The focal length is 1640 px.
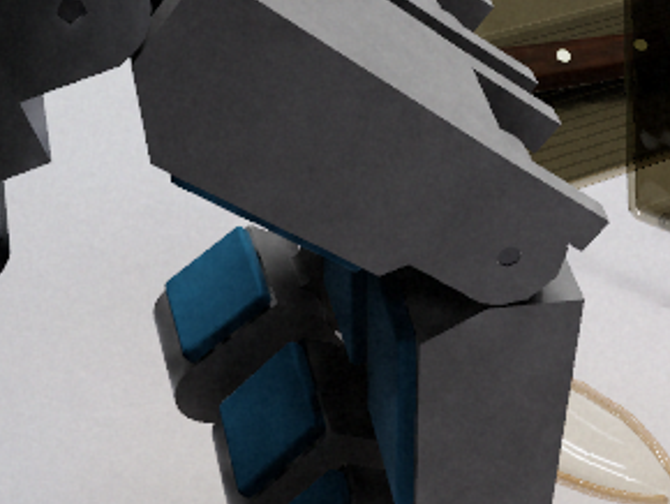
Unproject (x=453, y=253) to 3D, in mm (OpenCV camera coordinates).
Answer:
(14, 0, 198)

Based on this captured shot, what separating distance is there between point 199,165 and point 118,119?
39.6cm

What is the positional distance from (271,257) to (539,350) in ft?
0.297

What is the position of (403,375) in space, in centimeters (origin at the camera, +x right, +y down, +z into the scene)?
(0.9, 1.6, 21.1)

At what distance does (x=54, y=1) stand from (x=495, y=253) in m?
0.061

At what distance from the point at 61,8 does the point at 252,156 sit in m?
0.027

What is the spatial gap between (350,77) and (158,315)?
12.8 centimetres

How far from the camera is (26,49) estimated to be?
0.566ft

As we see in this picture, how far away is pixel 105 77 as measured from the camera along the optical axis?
621 millimetres

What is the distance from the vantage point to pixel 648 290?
0.412 metres

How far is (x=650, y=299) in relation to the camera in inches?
16.00

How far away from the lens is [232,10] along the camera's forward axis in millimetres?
173

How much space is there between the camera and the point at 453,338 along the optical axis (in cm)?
20.6

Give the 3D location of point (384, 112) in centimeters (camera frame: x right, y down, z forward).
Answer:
(0.6, -1.6, 18.4)

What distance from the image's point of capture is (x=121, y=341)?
16.18 inches

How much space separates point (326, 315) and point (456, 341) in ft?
0.252

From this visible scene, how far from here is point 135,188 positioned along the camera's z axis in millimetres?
510

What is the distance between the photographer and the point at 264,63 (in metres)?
0.178
